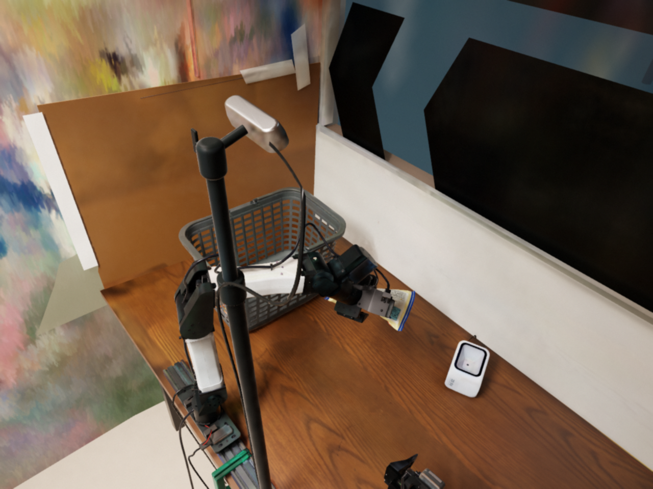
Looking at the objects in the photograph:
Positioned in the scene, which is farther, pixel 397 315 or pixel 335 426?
pixel 335 426

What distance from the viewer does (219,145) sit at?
0.42 m

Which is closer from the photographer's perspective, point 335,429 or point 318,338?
point 335,429

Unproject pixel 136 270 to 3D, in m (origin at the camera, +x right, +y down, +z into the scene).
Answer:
(-0.629, 0.086, 1.519)

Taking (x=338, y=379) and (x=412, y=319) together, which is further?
(x=412, y=319)

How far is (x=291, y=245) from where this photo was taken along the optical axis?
1.60 meters

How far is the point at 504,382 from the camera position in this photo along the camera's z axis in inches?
50.86

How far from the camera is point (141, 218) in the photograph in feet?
4.68

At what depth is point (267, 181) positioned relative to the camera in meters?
1.63

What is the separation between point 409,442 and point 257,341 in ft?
1.67

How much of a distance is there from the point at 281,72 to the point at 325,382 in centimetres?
94.8

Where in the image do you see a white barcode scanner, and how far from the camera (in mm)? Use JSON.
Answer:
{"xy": [459, 378], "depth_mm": 1231}

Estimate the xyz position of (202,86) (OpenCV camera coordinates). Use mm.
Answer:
(-356, -455, 1314)

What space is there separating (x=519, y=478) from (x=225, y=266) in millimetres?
964

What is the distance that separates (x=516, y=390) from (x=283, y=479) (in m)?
0.68

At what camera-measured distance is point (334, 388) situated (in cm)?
124.8

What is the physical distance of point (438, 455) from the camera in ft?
3.67

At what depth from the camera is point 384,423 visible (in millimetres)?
1178

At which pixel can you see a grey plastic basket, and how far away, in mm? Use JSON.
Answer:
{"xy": [252, 207], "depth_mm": 1435}

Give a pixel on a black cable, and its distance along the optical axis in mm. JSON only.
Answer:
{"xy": [302, 222], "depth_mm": 388}
